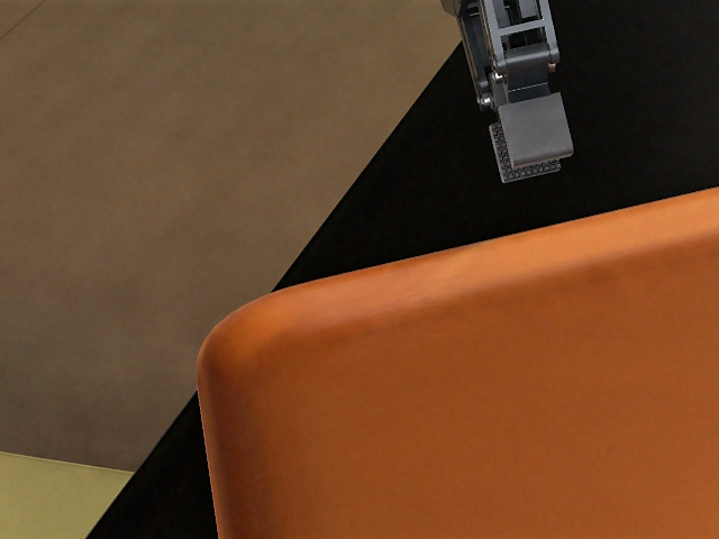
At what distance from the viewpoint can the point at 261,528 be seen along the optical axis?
1.661 feet

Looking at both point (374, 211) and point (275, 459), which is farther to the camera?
point (374, 211)

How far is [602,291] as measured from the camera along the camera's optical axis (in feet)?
1.888

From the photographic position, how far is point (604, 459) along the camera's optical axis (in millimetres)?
510

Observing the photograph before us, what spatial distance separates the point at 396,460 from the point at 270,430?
41 mm

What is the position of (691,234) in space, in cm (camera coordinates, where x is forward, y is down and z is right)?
(58.6, -1.1, 9.9)

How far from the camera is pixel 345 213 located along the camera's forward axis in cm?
64.6

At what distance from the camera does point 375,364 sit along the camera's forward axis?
56.4cm

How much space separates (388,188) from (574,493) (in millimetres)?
183

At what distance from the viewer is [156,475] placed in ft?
1.783

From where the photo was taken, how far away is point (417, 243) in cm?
62.3

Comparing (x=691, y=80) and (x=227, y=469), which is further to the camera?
(x=691, y=80)

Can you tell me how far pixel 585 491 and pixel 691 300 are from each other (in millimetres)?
88

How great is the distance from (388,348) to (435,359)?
16mm

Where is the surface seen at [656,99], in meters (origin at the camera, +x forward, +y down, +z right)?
(0.675, -0.059, 0.102)

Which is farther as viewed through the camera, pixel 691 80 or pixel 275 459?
pixel 691 80

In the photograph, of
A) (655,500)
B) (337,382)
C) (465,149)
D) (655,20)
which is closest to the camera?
(655,500)

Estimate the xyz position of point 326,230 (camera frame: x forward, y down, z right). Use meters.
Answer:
(0.639, -0.013, -0.011)

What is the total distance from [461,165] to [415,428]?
14.8cm

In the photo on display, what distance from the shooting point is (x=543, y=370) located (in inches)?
21.56

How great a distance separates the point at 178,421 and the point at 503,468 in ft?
0.338

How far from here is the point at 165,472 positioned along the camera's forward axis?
54.4 centimetres

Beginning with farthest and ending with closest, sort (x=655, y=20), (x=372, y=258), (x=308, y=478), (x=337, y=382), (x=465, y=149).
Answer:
(x=655, y=20) > (x=465, y=149) > (x=372, y=258) > (x=337, y=382) > (x=308, y=478)
